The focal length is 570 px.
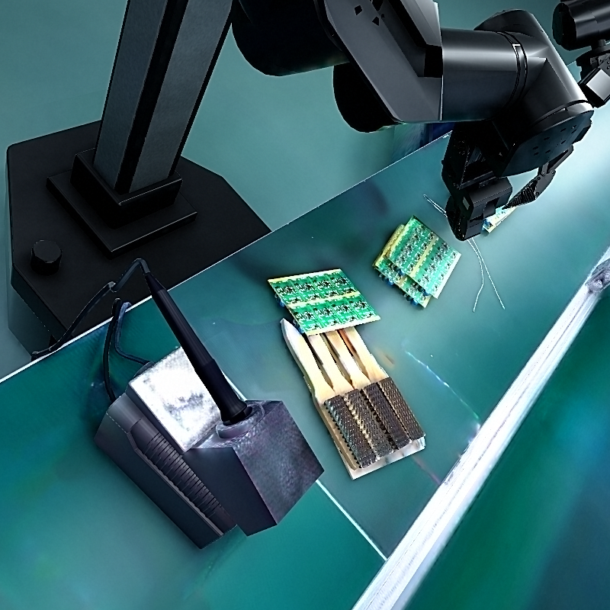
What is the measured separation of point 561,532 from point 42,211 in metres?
1.09

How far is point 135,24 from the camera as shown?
903 millimetres

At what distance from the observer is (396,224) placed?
0.93 metres

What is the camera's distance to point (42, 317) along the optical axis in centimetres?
110.4

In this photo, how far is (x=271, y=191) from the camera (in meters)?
1.96

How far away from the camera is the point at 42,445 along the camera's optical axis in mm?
512

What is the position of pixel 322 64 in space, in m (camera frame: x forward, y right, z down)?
(0.402, 0.012, -0.165)

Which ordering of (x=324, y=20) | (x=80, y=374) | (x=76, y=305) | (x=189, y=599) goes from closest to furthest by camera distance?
(x=324, y=20)
(x=189, y=599)
(x=80, y=374)
(x=76, y=305)

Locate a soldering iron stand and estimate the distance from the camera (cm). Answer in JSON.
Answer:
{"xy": [255, 468], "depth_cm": 43.2}

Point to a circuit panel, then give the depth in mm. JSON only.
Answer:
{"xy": [431, 250], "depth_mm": 885}

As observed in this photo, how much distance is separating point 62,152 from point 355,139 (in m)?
1.35

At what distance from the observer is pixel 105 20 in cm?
203.7

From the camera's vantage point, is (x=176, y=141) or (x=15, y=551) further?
(x=176, y=141)

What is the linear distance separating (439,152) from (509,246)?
0.22m

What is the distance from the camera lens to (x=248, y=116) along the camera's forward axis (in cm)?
211.6

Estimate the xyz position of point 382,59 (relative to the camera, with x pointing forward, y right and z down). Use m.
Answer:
(0.376, 0.049, -0.157)

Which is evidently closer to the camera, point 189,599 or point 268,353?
point 189,599

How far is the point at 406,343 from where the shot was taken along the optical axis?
2.611 ft

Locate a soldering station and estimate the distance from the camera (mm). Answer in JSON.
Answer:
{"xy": [133, 436], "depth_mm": 478}

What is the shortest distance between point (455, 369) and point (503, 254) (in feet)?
1.01
